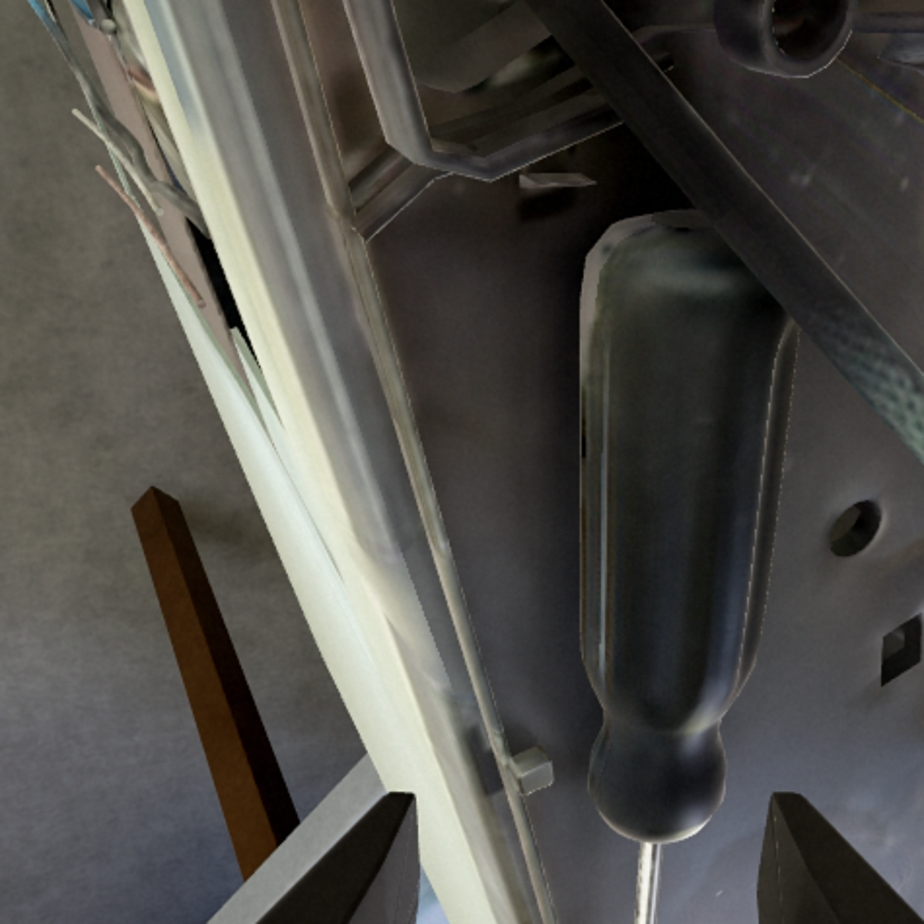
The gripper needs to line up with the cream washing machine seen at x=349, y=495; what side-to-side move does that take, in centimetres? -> 3.3 cm left
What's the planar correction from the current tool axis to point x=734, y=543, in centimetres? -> 1.7 cm right and 1.8 cm up
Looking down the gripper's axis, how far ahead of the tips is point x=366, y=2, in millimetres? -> 25 mm
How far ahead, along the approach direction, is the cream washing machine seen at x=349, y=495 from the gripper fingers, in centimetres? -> 4.4 cm
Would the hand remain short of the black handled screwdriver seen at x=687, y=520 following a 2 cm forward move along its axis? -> yes
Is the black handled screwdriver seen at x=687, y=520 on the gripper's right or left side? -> right
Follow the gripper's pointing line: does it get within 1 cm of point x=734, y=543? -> no
